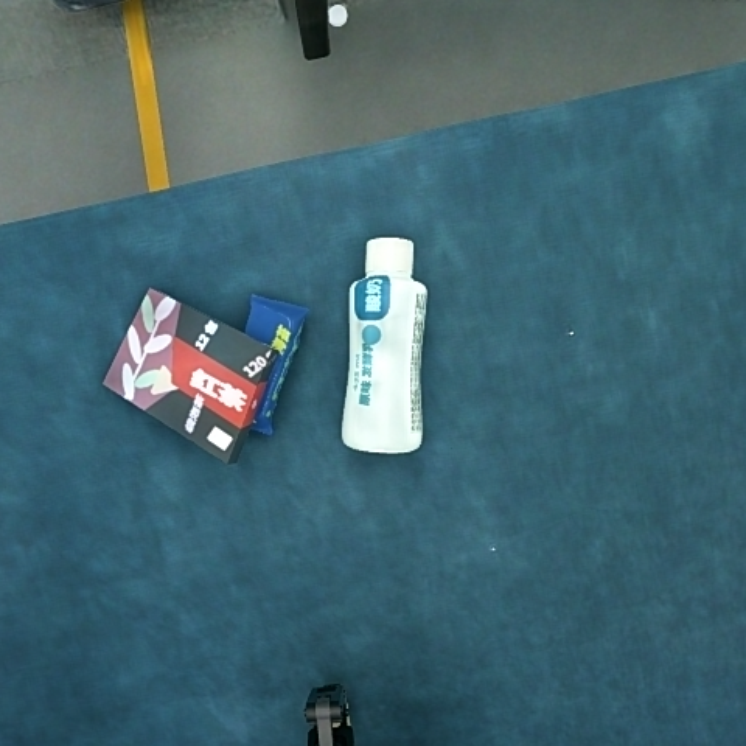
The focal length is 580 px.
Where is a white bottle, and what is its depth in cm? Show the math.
Pixel: (401, 306)
Edge pixels: (381, 451), (387, 270)
Size in the image = sqrt((387 - 381)^2 + (451 - 270)^2) = 181 px
Real size: about 14.2 cm
Depth = focal length * real size / size in the image = 580 * 14.2 / 181 = 45.5 cm
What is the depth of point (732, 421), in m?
0.49
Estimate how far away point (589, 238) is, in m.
0.50
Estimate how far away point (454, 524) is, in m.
0.51
